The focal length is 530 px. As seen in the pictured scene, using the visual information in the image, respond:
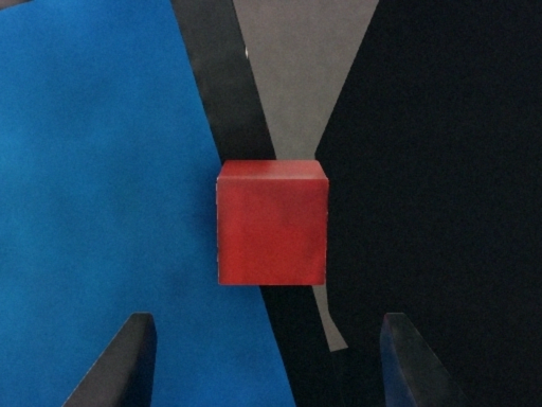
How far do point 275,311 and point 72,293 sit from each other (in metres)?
0.07

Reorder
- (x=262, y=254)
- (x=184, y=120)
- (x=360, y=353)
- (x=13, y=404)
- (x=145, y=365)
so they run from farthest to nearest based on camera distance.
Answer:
(x=360, y=353), (x=13, y=404), (x=184, y=120), (x=262, y=254), (x=145, y=365)

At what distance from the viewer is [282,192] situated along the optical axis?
0.14 m

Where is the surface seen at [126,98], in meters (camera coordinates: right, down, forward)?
(-0.044, -0.032, 0.162)

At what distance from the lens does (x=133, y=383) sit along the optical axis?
0.10 m

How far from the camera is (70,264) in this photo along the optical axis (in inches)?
6.90

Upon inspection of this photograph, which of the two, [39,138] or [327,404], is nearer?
[39,138]

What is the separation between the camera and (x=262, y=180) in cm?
13.8

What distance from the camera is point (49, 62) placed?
159 mm

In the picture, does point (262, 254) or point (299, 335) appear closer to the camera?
point (262, 254)

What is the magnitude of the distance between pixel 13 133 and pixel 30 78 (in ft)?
0.06

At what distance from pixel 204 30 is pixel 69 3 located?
0.131 ft

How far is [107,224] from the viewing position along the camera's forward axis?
0.17 metres

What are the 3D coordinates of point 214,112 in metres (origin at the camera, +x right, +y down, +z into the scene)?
(-0.017, -0.028, 0.164)

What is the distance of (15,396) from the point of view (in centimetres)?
18.8

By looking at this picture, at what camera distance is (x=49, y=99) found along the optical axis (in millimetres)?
162

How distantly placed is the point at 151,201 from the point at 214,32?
5.6 cm
